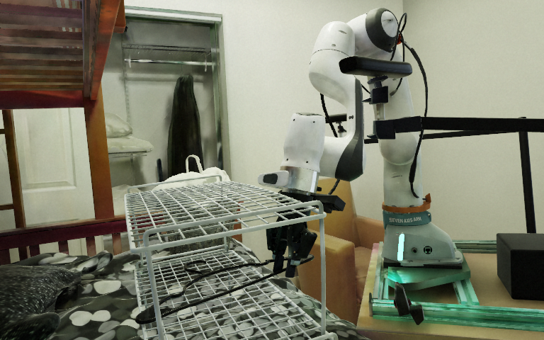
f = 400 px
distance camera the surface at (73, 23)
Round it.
About 0.7 metres
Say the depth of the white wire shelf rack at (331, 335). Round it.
About 0.5 metres
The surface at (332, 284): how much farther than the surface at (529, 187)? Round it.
About 0.8 metres
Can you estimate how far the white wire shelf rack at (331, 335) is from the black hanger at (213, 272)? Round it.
About 0.4 metres
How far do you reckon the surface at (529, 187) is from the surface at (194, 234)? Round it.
About 1.2 metres
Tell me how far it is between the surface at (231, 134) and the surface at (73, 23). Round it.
About 2.0 metres
